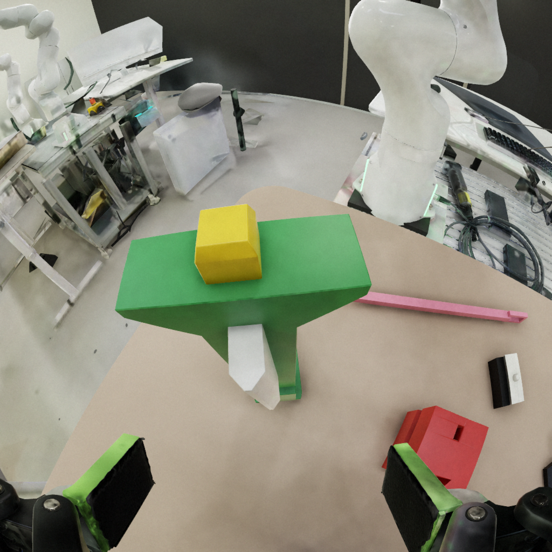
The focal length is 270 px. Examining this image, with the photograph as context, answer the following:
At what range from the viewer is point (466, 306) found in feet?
0.787

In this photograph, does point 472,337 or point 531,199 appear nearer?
point 472,337

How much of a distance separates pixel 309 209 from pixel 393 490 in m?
0.316

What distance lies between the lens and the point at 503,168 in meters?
0.592

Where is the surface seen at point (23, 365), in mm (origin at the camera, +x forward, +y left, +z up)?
(1113, 1594, -568)

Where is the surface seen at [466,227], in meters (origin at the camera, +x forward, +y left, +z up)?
(0.482, -0.414, 0.106)

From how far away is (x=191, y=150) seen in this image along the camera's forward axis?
1.532 meters

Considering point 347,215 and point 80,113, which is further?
point 80,113

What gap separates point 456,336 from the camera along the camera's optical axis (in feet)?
0.775

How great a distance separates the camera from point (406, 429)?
0.182 m

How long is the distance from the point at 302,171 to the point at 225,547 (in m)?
1.923

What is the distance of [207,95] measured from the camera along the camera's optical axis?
135.3 centimetres

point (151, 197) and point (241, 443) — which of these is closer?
point (241, 443)

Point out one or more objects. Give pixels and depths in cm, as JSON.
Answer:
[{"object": "rod", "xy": [476, 312], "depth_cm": 23.4}, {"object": "black white block", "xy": [502, 389], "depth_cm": 18.4}, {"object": "keyboard", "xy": [501, 145], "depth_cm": 56.4}]

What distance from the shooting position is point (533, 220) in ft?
1.672

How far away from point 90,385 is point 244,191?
148.3 centimetres

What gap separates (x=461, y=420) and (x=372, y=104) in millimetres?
865

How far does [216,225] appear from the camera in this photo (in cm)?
5.7
